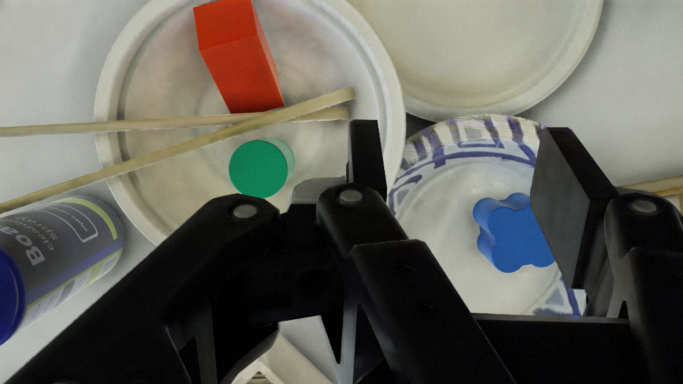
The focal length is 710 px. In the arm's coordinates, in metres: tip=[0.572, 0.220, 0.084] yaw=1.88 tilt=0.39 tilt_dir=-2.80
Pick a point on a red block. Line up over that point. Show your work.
Red block: at (217, 31)
Going straight down, the gripper lands at: (396, 135)
Gap right in the picture ≈ -0.089 m
Gap up in the picture ≈ 0.047 m
Picture right, in the arm's axes = (cos(yaw), sin(yaw)) = (cos(1.88), sin(1.88)) = (-0.304, 0.953)
Picture up, in the arm's axes = (-sin(yaw), cos(yaw)) = (-0.953, -0.304)
Move = gap right × picture right + gap up × picture up = -0.089 × (-0.304, 0.953) + 0.047 × (-0.953, -0.304) = (-0.018, -0.099) m
New position = tip + move = (0.572, 0.220) + (-0.018, -0.099) = (0.554, 0.121) m
Length of the move = √((-0.018)² + (-0.099)²) = 0.101 m
Lined up before the move (within 0.02 m)? 0.101 ≥ 0.02, so no
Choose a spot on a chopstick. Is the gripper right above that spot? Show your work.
Chopstick: at (331, 100)
Going straight down, the gripper lands at: (396, 135)
Gap right in the picture ≈ -0.032 m
Gap up in the picture ≈ 0.017 m
Picture right, in the arm's axes = (cos(yaw), sin(yaw)) = (cos(1.88), sin(1.88)) = (-0.304, 0.953)
Picture up, in the arm's axes = (-sin(yaw), cos(yaw)) = (-0.953, -0.304)
Move = gap right × picture right + gap up × picture up = -0.032 × (-0.304, 0.953) + 0.017 × (-0.953, -0.304) = (-0.006, -0.036) m
New position = tip + move = (0.572, 0.220) + (-0.006, -0.036) = (0.566, 0.184) m
Length of the move = √((-0.006)² + (-0.036)²) = 0.036 m
Lined up (within 0.02 m)? 0.036 ≥ 0.02, so no
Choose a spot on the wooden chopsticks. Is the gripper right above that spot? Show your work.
Wooden chopsticks: at (193, 123)
Going straight down, the gripper lands at: (396, 135)
Gap right in the picture ≈ -0.103 m
Gap up in the picture ≈ 0.003 m
Picture right, in the arm's axes = (cos(yaw), sin(yaw)) = (cos(1.88), sin(1.88)) = (-0.304, 0.953)
Picture up, in the arm's axes = (-sin(yaw), cos(yaw)) = (-0.953, -0.304)
Move = gap right × picture right + gap up × picture up = -0.103 × (-0.304, 0.953) + 0.003 × (-0.953, -0.304) = (0.028, -0.099) m
New position = tip + move = (0.572, 0.220) + (0.028, -0.099) = (0.600, 0.121) m
Length of the move = √(0.028² + (-0.099)²) = 0.103 m
Lined up (within 0.02 m)? 0.103 ≥ 0.02, so no
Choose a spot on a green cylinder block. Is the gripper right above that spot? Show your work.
Green cylinder block: at (273, 169)
Going straight down, the gripper lands at: (396, 135)
Gap right in the picture ≈ -0.060 m
Gap up in the picture ≈ -0.020 m
Picture right, in the arm's axes = (cos(yaw), sin(yaw)) = (cos(1.88), sin(1.88)) = (-0.304, 0.953)
Picture up, in the arm's axes = (-sin(yaw), cos(yaw)) = (-0.953, -0.304)
Move = gap right × picture right + gap up × picture up = -0.060 × (-0.304, 0.953) + (-0.020) × (-0.953, -0.304) = (0.037, -0.051) m
New position = tip + move = (0.572, 0.220) + (0.037, -0.051) = (0.609, 0.169) m
Length of the move = √(0.037² + (-0.051)²) = 0.063 m
Lined up (within 0.02 m)? 0.063 ≥ 0.02, so no
